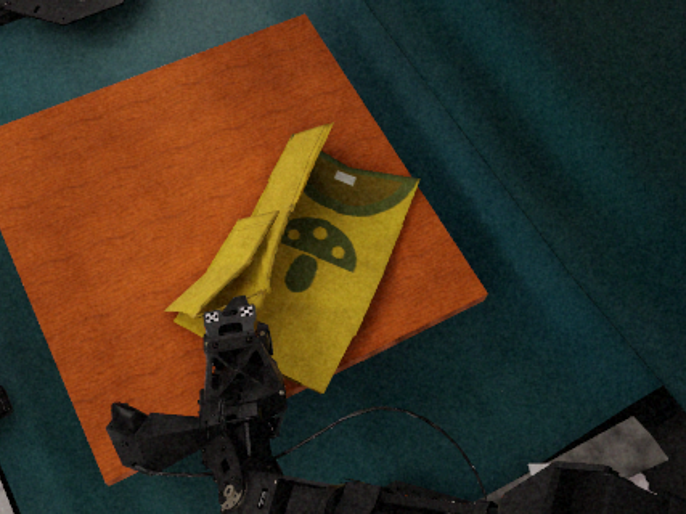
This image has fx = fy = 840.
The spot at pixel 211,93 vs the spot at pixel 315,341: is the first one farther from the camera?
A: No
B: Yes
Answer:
B
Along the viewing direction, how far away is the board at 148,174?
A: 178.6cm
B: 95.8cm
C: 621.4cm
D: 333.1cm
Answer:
B
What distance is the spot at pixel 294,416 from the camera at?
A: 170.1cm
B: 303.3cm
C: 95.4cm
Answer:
C
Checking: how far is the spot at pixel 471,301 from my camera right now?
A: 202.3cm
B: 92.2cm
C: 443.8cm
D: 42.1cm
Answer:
B
